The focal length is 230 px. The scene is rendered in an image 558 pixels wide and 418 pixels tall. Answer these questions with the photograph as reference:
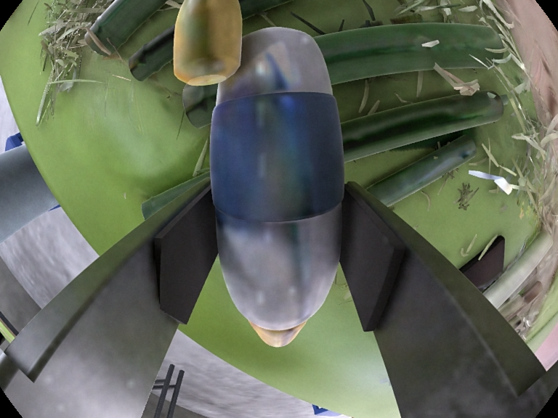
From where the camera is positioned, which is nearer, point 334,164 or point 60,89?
point 334,164

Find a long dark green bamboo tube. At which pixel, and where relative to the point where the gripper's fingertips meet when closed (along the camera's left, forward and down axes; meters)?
(406, 131), offset (-0.082, 0.030, -0.052)

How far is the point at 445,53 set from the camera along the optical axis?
0.095m

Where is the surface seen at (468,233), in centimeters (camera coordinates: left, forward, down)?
(-21.0, 19.1, 2.7)

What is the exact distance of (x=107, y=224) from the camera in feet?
0.607

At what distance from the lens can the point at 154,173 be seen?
6.47 inches

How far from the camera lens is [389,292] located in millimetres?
47

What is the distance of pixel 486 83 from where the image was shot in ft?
0.411

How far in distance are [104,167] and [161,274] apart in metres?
0.182

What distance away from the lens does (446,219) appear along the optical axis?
0.183m

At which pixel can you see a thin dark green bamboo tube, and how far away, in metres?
(143, 69), 0.114 metres

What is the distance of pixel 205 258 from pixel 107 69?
0.600 ft

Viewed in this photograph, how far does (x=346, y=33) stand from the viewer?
0.101m

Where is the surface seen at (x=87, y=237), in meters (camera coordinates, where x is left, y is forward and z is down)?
(0.216, 0.192, 0.032)

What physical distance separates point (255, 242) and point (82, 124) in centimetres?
20.7

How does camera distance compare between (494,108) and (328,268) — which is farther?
(494,108)

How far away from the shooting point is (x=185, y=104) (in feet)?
0.380

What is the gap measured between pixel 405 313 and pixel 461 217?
21.7cm

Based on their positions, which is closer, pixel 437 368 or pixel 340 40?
pixel 437 368
